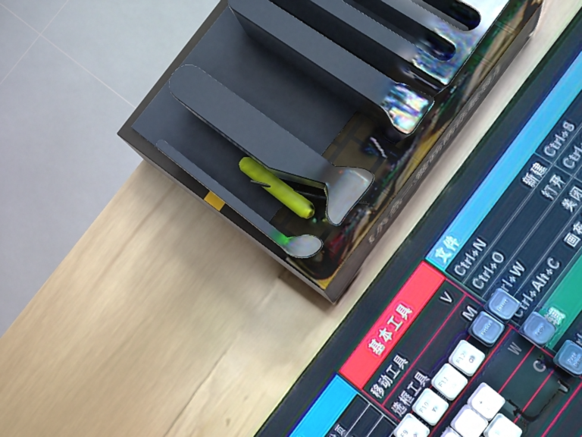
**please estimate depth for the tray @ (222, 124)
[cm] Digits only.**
31.2

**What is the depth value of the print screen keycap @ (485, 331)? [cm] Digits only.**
32.6

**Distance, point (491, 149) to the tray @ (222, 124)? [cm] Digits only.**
18.5

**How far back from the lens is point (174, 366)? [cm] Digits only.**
37.3

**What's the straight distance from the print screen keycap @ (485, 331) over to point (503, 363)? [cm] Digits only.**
2.6

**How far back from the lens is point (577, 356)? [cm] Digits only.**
31.4

